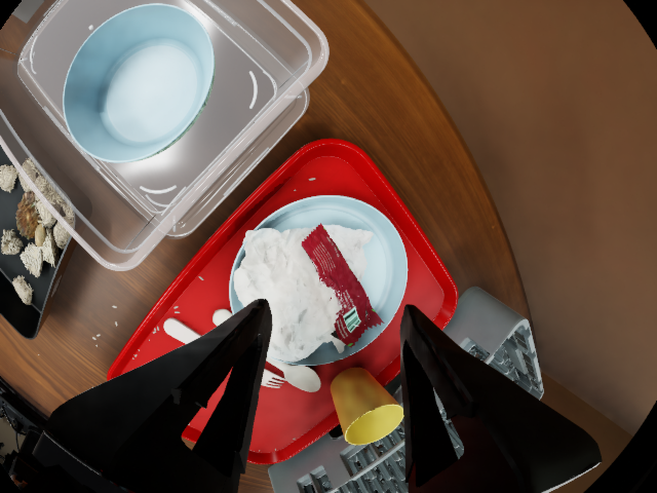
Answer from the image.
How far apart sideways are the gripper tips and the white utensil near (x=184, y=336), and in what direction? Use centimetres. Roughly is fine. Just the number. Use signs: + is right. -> -16
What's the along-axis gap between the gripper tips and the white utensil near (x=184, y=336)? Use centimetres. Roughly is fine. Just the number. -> 8
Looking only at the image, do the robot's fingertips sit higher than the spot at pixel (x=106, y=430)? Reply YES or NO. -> YES
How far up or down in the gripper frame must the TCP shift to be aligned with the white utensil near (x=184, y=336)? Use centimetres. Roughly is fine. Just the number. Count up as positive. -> -13
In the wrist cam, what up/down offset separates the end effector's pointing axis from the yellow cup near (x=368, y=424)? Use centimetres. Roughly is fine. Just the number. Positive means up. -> -28
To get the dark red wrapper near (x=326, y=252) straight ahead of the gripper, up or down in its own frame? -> down
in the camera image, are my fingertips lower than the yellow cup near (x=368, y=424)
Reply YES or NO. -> NO
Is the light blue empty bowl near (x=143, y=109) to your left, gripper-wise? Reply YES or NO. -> YES
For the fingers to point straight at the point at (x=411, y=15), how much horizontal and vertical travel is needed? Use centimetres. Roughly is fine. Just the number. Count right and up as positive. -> +7, +17
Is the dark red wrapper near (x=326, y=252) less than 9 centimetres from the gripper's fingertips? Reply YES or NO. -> NO
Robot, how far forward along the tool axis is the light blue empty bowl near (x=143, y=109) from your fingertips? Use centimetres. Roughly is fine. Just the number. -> 12
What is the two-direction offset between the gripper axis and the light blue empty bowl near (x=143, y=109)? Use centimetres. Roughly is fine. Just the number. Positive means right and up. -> -16, +9
